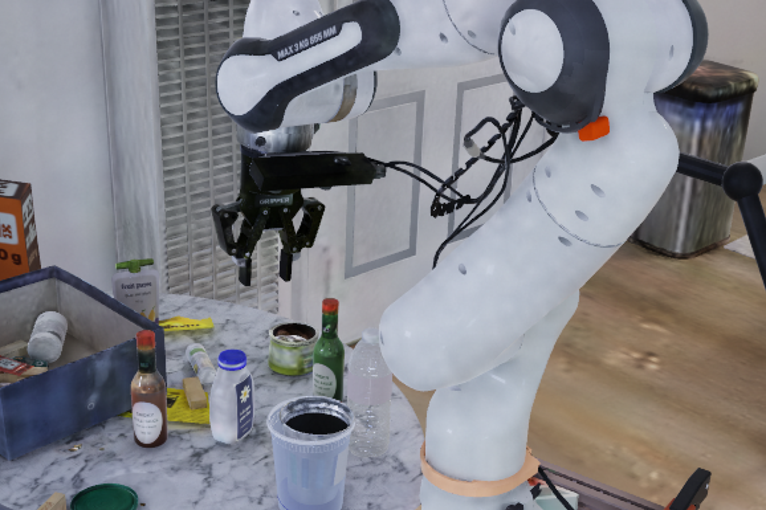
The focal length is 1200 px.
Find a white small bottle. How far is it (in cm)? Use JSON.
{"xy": [47, 318], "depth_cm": 195.9}
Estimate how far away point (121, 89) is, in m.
2.698
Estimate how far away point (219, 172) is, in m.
2.838
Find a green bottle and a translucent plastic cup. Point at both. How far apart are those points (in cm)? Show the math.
Green bottle: pixel (326, 349), depth ~ 183.4 cm
Translucent plastic cup: pixel (312, 493), depth ~ 158.1 cm
Offset in the image plane ~ 17.8 cm
Depth offset = 183.4 - 158.1 = 25.3 cm
Straight-line distance = sqrt(offset in the image plane**2 + depth offset**2) = sqrt(17.8**2 + 25.3**2) = 30.9 cm
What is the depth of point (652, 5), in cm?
102.9
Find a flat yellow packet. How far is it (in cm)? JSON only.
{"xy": [180, 325], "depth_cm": 208.0}
